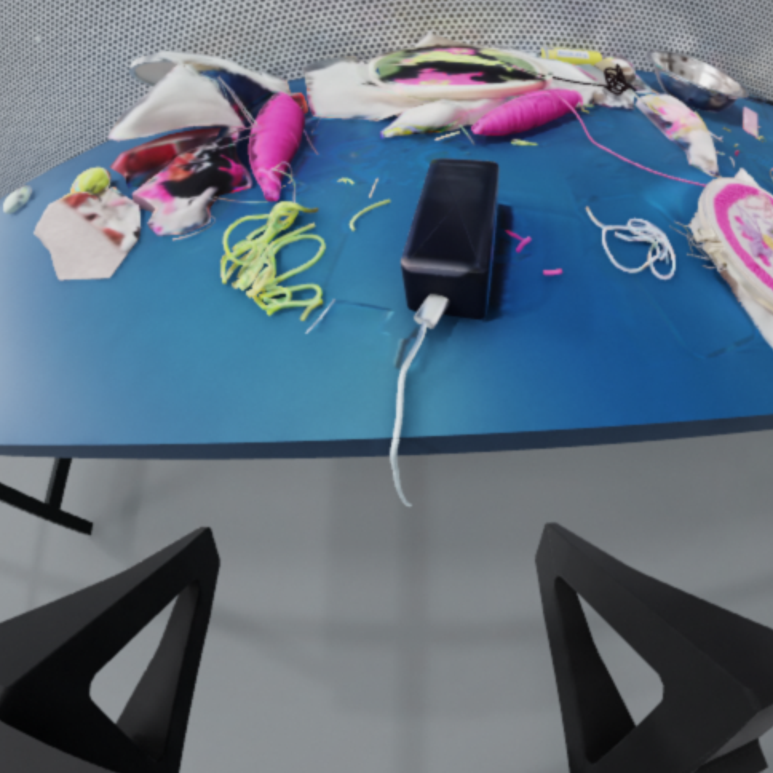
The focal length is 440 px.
Q: Which is more near to the fingers, the embroidery hoop near (761, 261) or the black power bank near (432, 289)?
(A) the embroidery hoop (B) the black power bank
A: (B) the black power bank
Q: Would the spot at pixel (257, 299) remain out ahead of the end effector after it moves 500 millimetres forward?
(A) Yes (B) No
A: (B) No
Q: how far left or right do the fingers have to go to be in line with the pink yarn spool near (511, 110)
(A) right by 132 millimetres (B) left by 132 millimetres
A: (A) right by 132 millimetres
Q: how much do i slide the jaws over and up or down so they're lined up on the spot at pixel (190, 181)
(A) left by 203 millimetres; down by 129 millimetres (B) right by 203 millimetres; down by 129 millimetres (C) right by 203 millimetres; up by 129 millimetres (D) left by 203 millimetres; up by 129 millimetres
A: (D) left by 203 millimetres; up by 129 millimetres
Q: lateral/vertical alignment correction for the spot at pixel (257, 299)
(A) left by 94 millimetres; up by 19 millimetres (B) right by 94 millimetres; up by 19 millimetres
A: (A) left by 94 millimetres; up by 19 millimetres
